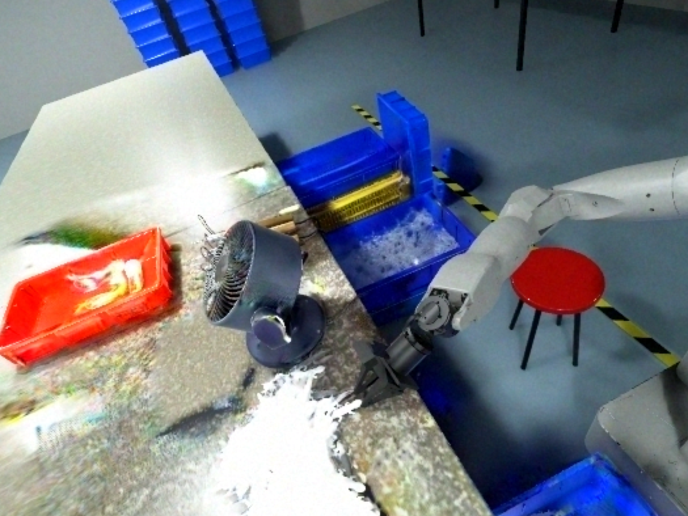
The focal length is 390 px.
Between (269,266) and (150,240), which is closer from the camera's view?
(269,266)

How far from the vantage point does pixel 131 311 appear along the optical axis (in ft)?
3.420

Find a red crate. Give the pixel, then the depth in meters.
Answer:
[50, 303], 1.183 meters

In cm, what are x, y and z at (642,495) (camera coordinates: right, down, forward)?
(78.0, 62.1, 101.3)

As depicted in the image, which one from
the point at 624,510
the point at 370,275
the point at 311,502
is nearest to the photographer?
the point at 311,502

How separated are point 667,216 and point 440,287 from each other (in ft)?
1.473

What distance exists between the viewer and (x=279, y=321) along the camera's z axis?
69.1cm

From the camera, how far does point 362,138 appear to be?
2.283 m

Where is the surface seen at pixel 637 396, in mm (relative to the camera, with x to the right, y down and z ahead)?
(822, 387, 1087)

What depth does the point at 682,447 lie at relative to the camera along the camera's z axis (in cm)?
96.6

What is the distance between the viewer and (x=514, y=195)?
92.4cm

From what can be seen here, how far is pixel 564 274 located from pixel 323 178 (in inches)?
52.43

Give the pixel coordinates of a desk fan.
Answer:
[249, 286]

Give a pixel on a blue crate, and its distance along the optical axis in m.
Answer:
[380,291], 1.596 m

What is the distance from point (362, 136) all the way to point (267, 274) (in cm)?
176.3

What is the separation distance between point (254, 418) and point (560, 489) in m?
0.934

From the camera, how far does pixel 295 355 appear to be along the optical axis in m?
0.825

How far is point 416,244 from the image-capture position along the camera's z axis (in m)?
1.767

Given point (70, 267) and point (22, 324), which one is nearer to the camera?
point (22, 324)

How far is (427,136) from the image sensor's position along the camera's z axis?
1.836 meters
